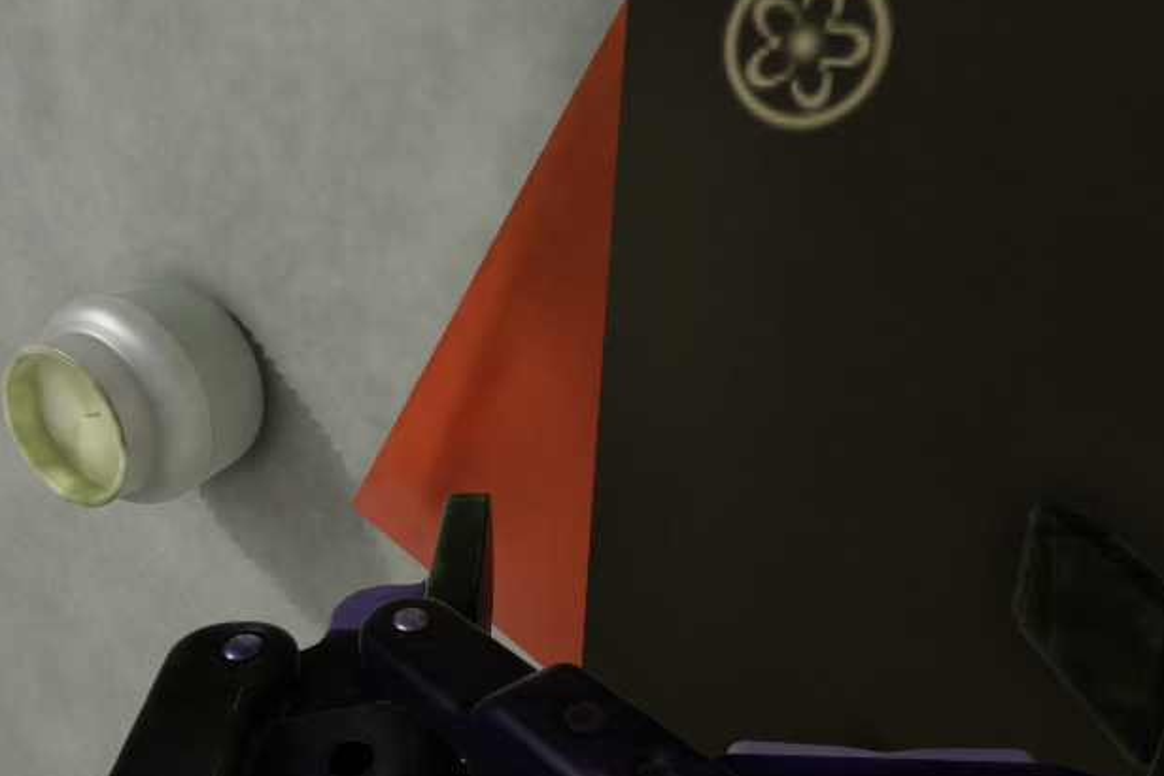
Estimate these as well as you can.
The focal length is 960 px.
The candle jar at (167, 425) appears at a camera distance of 33 centimeters.
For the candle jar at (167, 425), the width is 9 centimeters.
